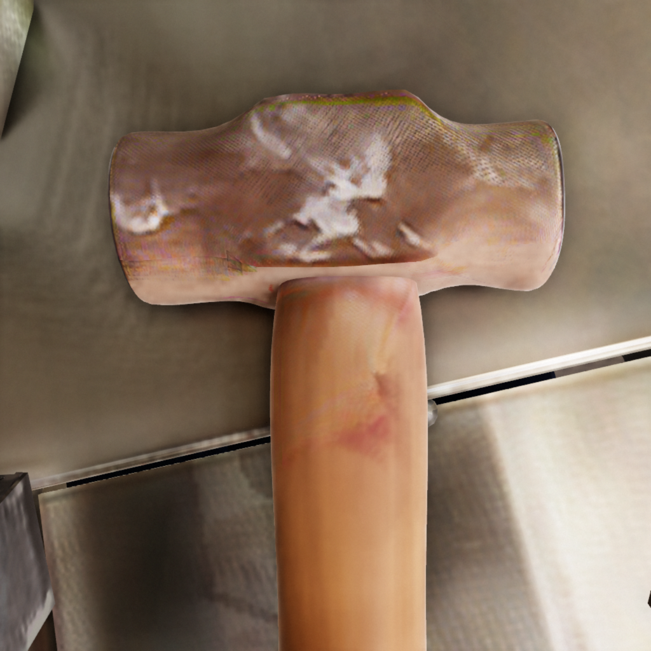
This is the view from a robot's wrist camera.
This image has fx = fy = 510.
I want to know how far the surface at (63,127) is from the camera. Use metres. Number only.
0.121

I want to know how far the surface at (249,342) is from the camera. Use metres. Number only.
0.112

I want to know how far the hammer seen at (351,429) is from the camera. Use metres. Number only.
0.082

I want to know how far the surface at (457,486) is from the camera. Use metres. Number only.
0.122

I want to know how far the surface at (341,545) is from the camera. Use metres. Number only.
0.079

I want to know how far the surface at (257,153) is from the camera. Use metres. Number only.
0.084

